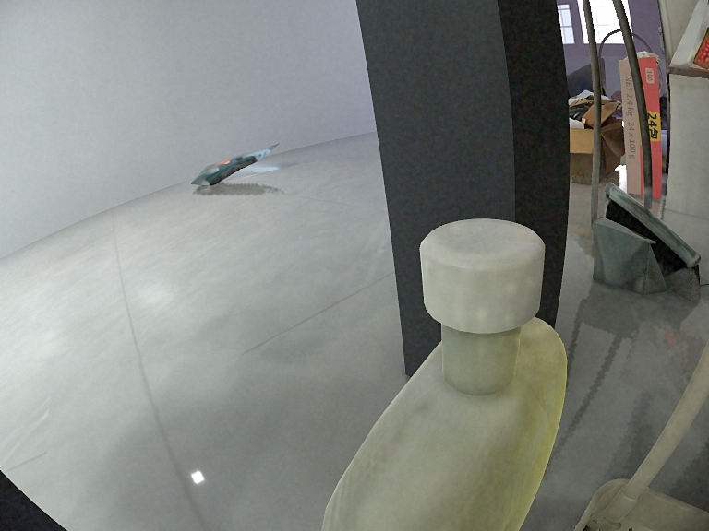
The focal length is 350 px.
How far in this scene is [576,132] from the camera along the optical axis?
1056 mm

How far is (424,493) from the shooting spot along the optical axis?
8.4cm

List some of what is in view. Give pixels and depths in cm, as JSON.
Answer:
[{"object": "dustpan", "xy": [642, 274], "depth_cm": 47.2}]

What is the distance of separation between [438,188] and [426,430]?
0.229m

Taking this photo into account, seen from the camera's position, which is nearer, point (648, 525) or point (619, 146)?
point (648, 525)

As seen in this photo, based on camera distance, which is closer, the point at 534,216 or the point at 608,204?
the point at 534,216

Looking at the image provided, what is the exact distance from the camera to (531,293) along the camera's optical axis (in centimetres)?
8.4

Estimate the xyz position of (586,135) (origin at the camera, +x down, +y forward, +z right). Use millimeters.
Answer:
(-469, 1022, 833)

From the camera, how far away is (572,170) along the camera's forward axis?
1.127 metres

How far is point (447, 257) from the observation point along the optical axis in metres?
0.086

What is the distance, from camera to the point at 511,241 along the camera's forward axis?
8.9 cm

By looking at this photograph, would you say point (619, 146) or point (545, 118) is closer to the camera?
point (545, 118)

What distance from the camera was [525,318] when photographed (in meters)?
0.086

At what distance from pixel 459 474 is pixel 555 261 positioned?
0.314m

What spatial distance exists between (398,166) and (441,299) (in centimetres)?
24.8

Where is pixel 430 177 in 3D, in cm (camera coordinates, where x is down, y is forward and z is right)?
(-7.6, 29.3, 6.5)

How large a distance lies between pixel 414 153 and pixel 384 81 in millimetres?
71

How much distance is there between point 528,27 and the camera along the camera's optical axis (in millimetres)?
208
